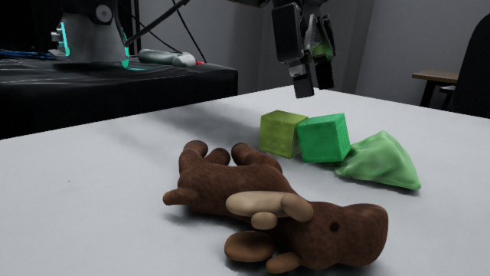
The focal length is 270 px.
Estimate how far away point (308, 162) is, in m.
0.384
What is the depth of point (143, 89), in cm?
60.5
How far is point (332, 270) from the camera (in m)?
0.210
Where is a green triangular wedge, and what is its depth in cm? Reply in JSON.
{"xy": [380, 165], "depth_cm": 32.4}
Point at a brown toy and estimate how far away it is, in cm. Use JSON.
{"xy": [327, 229], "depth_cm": 18.8}
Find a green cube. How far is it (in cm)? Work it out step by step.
Location: (325, 129)
Opposite edges: (300, 144), (348, 135)
Apparent span = sqrt((348 - 300)^2 + (144 - 135)^2) = 49 px
Actual span ≈ 6.9 cm
Depth = focal length * actual span / apparent span = 270 * 6.9 / 49 = 38.0 cm
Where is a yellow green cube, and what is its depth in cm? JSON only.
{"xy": [278, 140], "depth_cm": 39.8}
